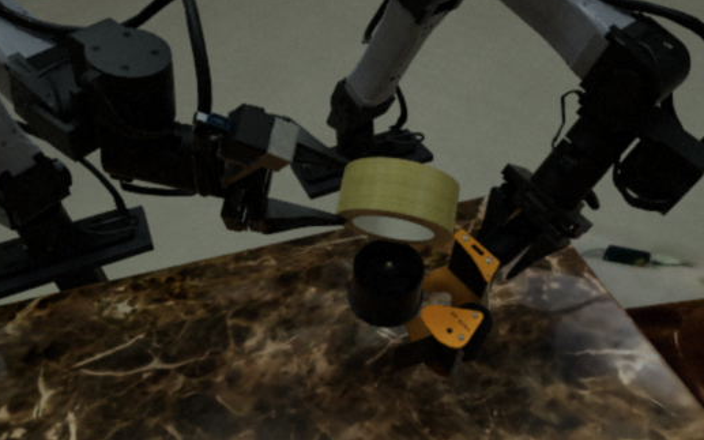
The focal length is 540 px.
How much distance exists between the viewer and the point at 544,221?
1.744 ft

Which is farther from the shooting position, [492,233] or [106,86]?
[492,233]

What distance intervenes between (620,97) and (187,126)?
0.376 meters

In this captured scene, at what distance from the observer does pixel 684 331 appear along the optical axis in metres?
1.007

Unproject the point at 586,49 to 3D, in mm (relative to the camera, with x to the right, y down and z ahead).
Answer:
(210, -152, 464)

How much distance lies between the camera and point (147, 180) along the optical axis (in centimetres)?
47.1

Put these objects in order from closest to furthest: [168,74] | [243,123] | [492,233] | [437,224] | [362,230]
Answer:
1. [243,123]
2. [168,74]
3. [437,224]
4. [362,230]
5. [492,233]

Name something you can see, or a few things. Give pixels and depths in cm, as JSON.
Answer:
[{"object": "pale yellow tape roll", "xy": [369, 202], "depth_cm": 44.9}]

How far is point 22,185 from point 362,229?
0.428 m

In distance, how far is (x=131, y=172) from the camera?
1.518ft

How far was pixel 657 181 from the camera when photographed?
48.0 centimetres

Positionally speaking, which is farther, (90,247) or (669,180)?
(90,247)

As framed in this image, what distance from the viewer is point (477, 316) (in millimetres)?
491

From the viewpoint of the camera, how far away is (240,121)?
37.5 cm

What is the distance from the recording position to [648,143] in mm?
469

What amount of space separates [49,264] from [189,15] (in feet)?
1.702

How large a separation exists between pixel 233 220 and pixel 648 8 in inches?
15.93

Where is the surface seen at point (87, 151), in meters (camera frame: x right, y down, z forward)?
(-0.224, -0.058, 0.482)
